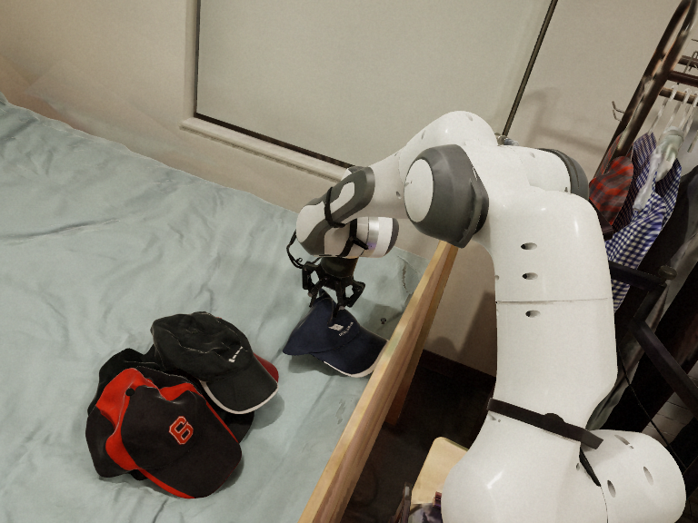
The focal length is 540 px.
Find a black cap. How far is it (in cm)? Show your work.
Location: (213, 357)
Endpoints: (152, 322), (275, 394)
Size in the image = sqrt((275 - 152)**2 + (394 - 322)**2) = 143 px
True size ~ 27.7 cm
Distance from the camera = focal length * true size / size in the image = 540 * 27.7 / 143 = 104.6 cm
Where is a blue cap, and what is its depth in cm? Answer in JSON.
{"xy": [344, 346], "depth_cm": 114.8}
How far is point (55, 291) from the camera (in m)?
1.237
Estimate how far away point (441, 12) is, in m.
1.788
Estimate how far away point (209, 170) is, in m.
2.333
